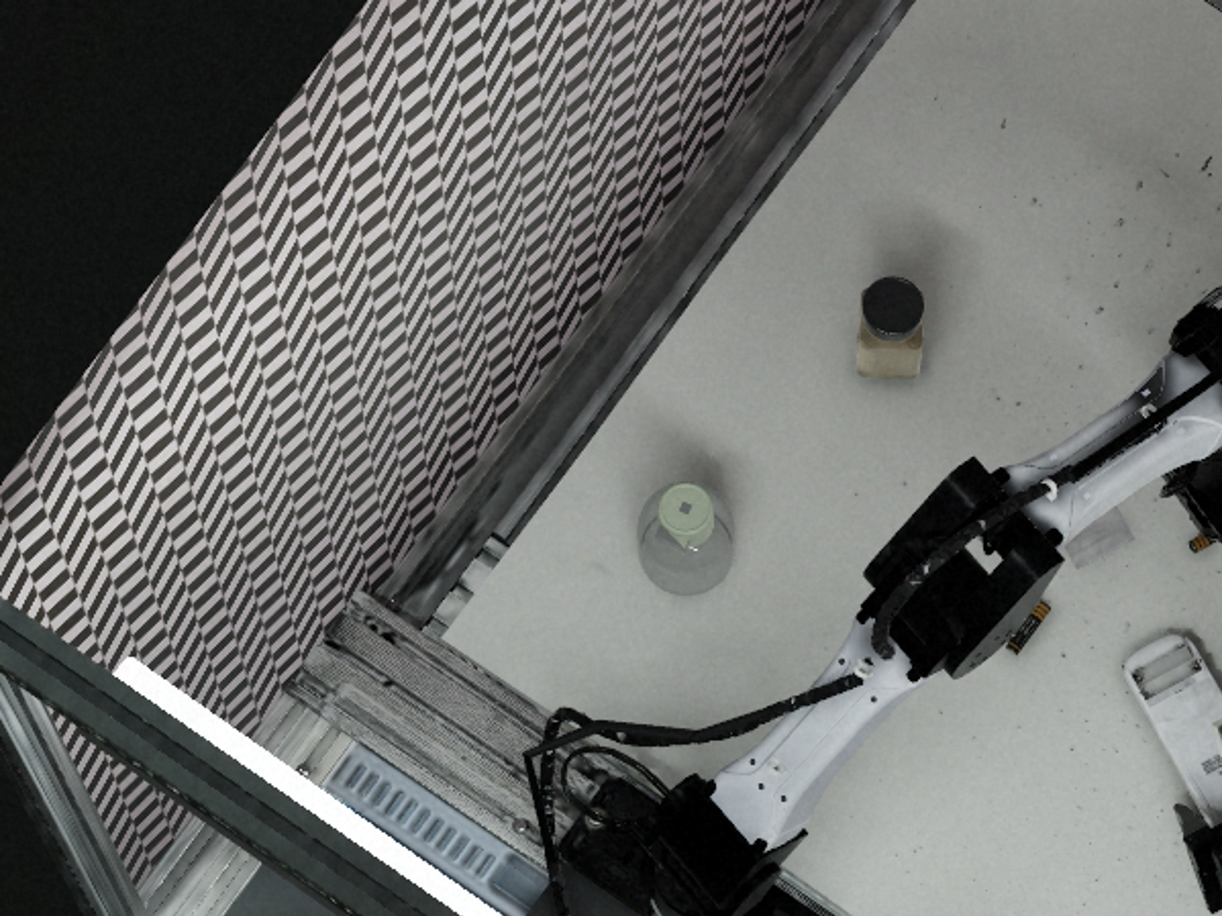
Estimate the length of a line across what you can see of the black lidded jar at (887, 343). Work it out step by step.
True size ~ 4.5 cm
Edge pixels: (856, 341), (922, 346)
Size in pixels = sqrt((922 - 856)**2 + (346 - 341)**2) = 66 px
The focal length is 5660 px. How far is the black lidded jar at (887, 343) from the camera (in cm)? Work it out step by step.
Distance from the camera = focal length * true size / size in pixels = 5660 * 4.5 / 66 = 385.9 cm
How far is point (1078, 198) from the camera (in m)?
4.020
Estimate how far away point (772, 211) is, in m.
4.015
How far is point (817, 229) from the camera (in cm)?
401.2
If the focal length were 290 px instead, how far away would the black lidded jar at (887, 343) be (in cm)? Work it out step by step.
Distance from the camera = focal length * true size / size in pixels = 290 * 4.5 / 66 = 19.8 cm
